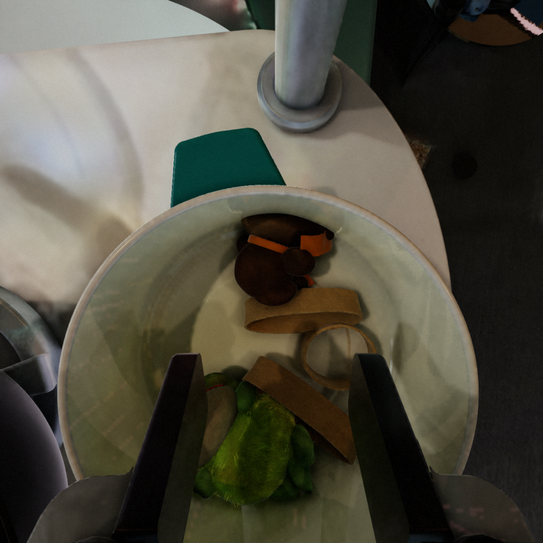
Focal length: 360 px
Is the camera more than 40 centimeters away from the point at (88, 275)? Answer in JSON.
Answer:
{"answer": false}
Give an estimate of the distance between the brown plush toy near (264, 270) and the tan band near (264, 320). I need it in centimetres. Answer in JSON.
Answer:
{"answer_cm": 2.8}
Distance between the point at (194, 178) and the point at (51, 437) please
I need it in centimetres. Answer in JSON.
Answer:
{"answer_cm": 11.8}
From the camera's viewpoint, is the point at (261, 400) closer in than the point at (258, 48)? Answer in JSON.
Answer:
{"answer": true}
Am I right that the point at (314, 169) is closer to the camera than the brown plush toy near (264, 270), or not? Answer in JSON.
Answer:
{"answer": false}
